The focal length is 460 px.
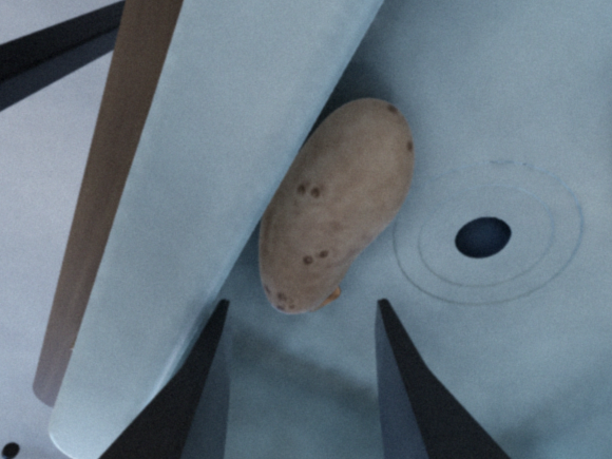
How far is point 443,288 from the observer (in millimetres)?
173

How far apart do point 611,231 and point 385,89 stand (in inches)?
3.47

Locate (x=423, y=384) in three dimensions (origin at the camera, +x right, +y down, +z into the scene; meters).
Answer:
(0.025, 0.034, 0.100)

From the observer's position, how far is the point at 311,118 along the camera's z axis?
0.086 m

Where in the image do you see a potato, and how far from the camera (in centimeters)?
(331, 215), 11.9 centimeters

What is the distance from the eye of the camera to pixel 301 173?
123 millimetres

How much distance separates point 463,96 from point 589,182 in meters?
0.049

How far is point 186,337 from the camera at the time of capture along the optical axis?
12.3 cm

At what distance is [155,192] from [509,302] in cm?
13.6

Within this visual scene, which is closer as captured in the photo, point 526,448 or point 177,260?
point 177,260

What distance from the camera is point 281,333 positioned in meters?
0.195

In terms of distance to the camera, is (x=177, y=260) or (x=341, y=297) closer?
(x=177, y=260)

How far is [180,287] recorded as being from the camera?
110 millimetres

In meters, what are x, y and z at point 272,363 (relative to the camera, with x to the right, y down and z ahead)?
(-0.014, 0.058, 0.201)

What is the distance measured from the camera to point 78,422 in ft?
0.489

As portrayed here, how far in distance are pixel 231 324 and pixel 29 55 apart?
1.393 ft

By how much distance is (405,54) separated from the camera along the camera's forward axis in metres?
0.127

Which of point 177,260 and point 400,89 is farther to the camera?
point 400,89
